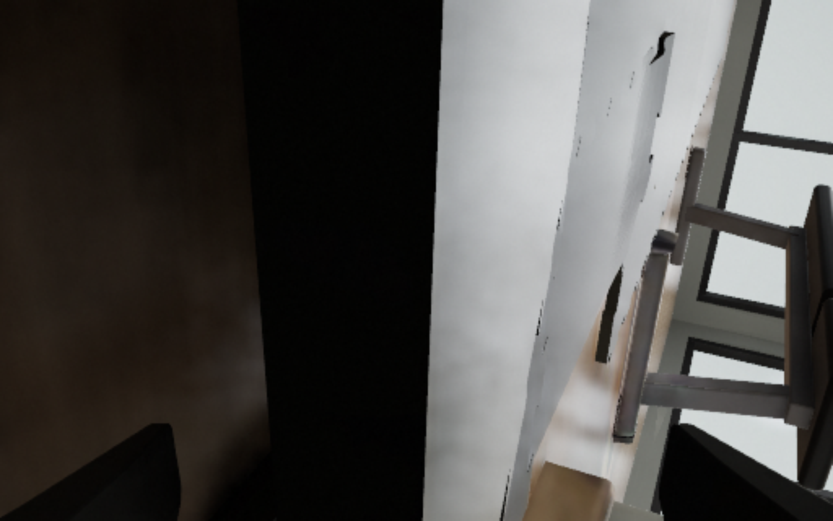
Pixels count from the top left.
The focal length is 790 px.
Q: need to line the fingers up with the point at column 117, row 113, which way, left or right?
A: I'm going with left.
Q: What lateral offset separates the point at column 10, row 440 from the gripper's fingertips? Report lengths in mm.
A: Roughly 80 mm left for the point at column 10, row 440.
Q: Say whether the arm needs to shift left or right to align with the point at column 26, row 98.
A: left
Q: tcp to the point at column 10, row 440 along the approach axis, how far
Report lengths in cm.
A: Still 3.2 cm.
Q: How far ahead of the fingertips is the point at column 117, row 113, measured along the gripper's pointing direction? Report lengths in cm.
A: About 6.9 cm.
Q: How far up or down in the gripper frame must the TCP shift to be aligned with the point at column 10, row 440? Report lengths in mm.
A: Shift 22 mm down.
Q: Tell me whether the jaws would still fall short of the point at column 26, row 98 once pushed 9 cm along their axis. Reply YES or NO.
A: NO
